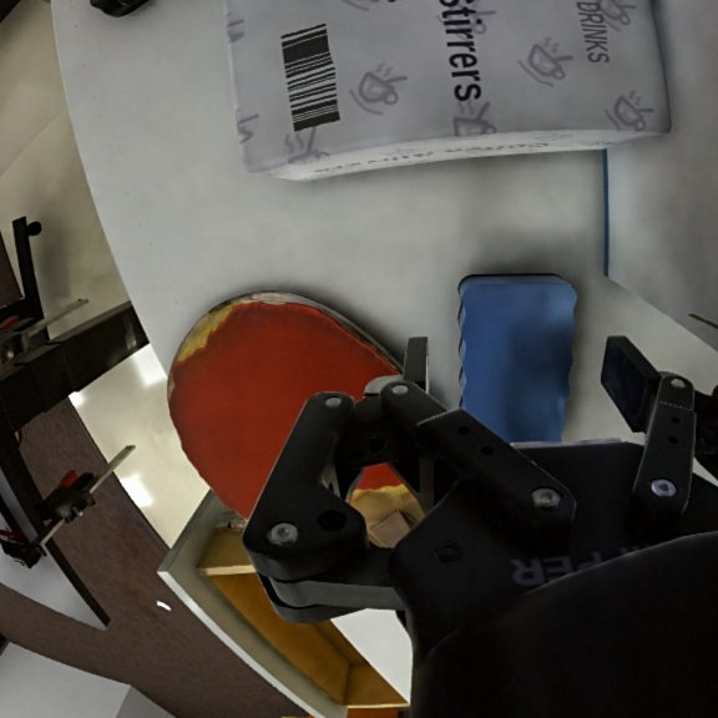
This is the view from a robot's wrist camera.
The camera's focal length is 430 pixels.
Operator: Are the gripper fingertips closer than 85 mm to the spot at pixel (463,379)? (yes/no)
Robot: Yes.
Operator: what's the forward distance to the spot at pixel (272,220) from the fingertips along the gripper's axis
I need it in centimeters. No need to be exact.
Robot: That'd be 4 cm.
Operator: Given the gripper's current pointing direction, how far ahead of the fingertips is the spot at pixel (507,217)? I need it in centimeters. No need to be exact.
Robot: 4 cm ahead.
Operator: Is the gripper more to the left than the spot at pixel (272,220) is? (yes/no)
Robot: No.
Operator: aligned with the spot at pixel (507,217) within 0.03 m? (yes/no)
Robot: No.
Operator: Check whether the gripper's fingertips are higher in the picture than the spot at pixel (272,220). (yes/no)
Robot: No.
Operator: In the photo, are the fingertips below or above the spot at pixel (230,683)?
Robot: The fingertips appear above the spot at pixel (230,683) in the photo.
